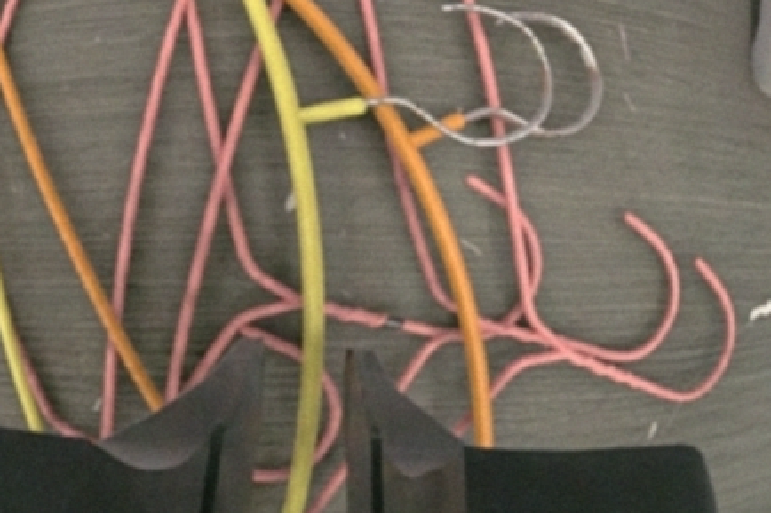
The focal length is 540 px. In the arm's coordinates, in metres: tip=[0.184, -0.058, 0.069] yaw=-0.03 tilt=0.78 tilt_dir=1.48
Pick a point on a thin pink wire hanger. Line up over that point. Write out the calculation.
Thin pink wire hanger: pixel (230, 197)
Where the gripper would land: (304, 323)
Error right in the image: about -0.025 m
Error up in the image: about 0.037 m
Image right, in the arm's axes = (cos(yaw), sin(yaw)) = (cos(-0.03), sin(-0.03)) = (1.000, -0.030)
Image up, in the arm's axes = (-sin(yaw), cos(yaw)) = (0.030, 1.000)
Move = error right * image right + error up * image up = -0.025 * (1.000, -0.030) + 0.037 * (0.030, 1.000) = (-0.024, 0.038) m
Goal = tip + move = (0.184, -0.058) + (-0.024, 0.038) = (0.160, -0.020) m
Length of the move = sqrt((-0.024)^2 + 0.038^2) = 0.045 m
Lined up before moving (within 0.02 m)? 0.045 >= 0.02, so no
